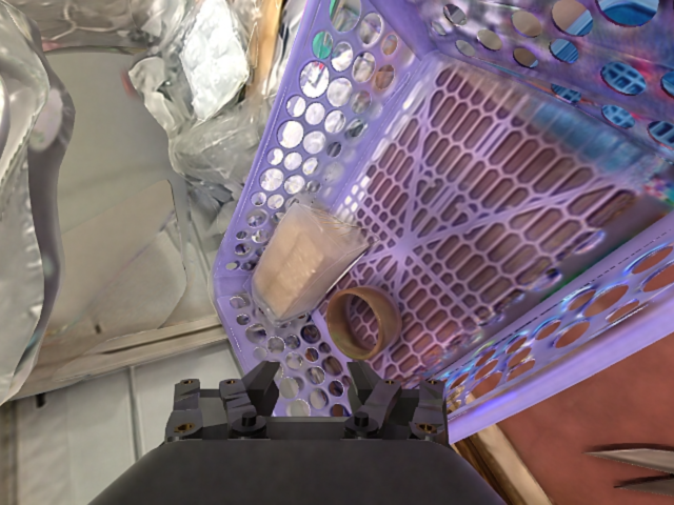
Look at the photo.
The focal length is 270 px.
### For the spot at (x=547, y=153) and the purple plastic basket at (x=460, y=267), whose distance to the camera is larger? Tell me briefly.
That would be the purple plastic basket at (x=460, y=267).

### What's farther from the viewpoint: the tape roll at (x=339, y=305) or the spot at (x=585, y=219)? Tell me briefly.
The tape roll at (x=339, y=305).

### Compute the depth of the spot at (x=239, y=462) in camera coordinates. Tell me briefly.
Looks like 5.9 cm.

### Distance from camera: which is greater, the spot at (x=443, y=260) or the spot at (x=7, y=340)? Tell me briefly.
The more distant is the spot at (x=443, y=260).

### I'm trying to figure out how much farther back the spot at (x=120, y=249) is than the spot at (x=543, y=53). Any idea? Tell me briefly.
Close to 14.9 cm.

